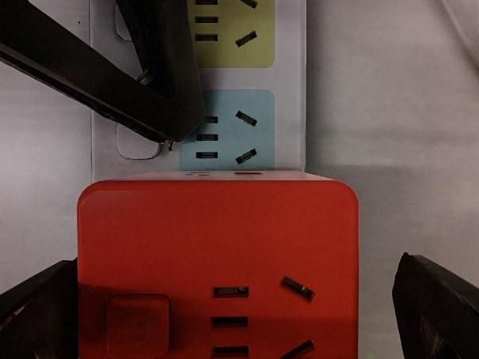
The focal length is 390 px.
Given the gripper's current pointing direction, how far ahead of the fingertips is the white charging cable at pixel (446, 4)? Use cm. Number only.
10.7
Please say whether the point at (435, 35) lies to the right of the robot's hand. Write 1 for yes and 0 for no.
1
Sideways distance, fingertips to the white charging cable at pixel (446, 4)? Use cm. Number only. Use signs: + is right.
8.3
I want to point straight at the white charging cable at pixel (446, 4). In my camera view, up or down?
up
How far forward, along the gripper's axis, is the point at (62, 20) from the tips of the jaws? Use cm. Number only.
10.6
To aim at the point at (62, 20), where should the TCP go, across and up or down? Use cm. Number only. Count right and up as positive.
-7.9, 4.4
